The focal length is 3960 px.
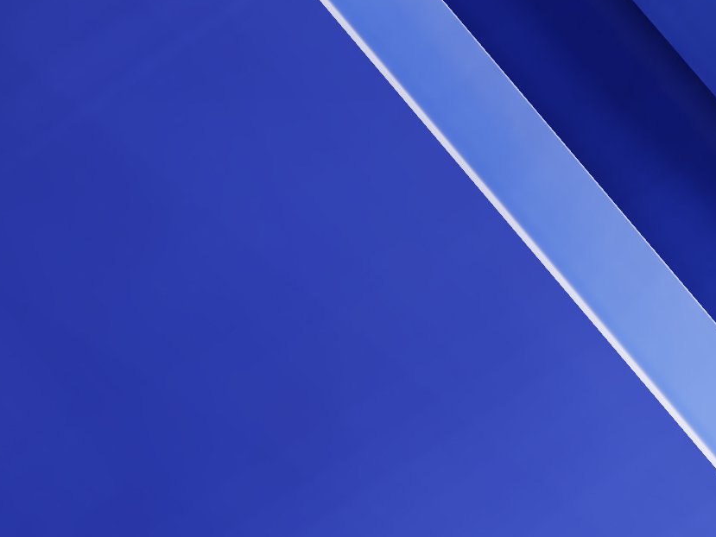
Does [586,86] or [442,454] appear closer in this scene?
[442,454]

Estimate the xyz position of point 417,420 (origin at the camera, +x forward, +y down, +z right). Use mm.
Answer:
(440, 17, 7)

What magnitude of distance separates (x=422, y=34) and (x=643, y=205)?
9.8 centimetres

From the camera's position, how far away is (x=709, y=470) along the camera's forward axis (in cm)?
42.9

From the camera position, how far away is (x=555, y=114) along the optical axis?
1.725 ft

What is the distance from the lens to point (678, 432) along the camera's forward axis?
16.87 inches

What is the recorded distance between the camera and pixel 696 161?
51.9 centimetres

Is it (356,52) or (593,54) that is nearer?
(356,52)

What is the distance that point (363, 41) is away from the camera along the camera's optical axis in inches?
16.81

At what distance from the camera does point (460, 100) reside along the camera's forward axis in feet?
1.42

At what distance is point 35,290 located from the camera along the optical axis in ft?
1.49

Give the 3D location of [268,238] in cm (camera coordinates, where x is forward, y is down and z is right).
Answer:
(43.9, -0.3, -1.0)

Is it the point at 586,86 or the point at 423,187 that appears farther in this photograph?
the point at 586,86

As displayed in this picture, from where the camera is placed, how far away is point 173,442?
45.3 centimetres

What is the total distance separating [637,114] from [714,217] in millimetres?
17

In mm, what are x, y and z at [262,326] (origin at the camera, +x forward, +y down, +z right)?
(444, 7, -11)

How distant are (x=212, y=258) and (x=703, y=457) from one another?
60 mm

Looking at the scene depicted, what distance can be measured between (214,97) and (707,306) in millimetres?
114

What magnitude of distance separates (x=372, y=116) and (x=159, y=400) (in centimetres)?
4.6

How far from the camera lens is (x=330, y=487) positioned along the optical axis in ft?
1.47
